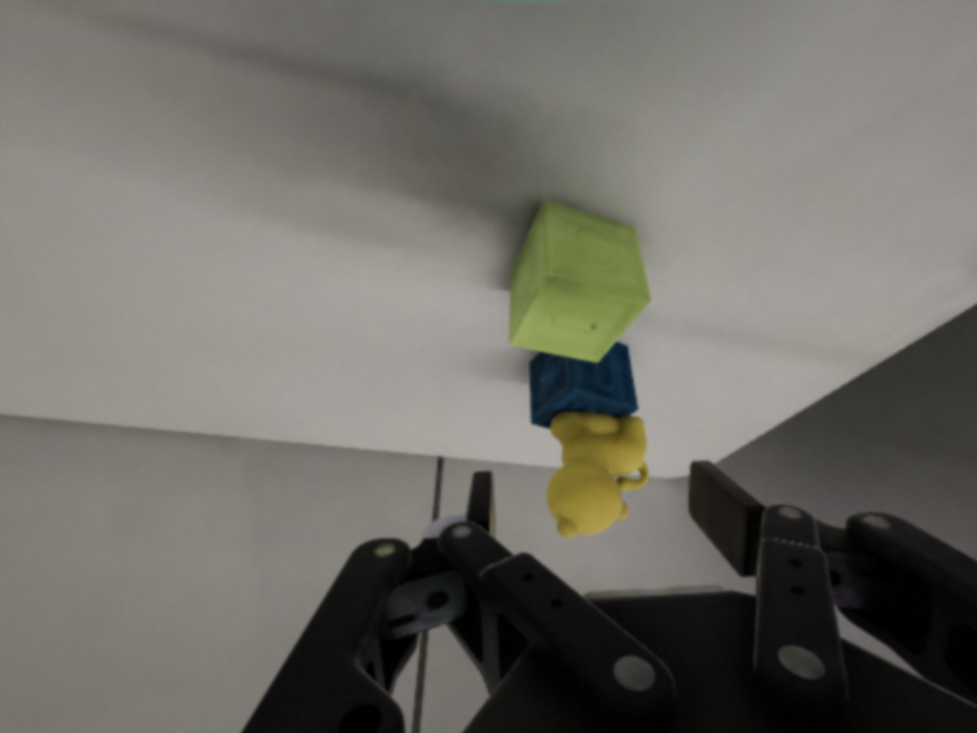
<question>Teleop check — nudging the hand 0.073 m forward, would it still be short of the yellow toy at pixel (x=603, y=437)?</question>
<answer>Yes.</answer>
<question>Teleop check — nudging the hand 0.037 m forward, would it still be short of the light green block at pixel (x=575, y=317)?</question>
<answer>Yes.</answer>
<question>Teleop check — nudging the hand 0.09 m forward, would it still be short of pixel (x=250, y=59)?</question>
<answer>No.</answer>
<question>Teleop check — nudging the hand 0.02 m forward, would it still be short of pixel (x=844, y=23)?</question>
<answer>Yes.</answer>
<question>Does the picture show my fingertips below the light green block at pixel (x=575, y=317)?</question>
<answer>Yes.</answer>
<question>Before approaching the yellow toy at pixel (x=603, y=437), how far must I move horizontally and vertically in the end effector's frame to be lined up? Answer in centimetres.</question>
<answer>Right 3.4 cm; down 2.6 cm.</answer>
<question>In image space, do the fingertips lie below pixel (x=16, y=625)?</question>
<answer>No.</answer>
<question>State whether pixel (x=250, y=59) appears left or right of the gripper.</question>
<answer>Left.</answer>
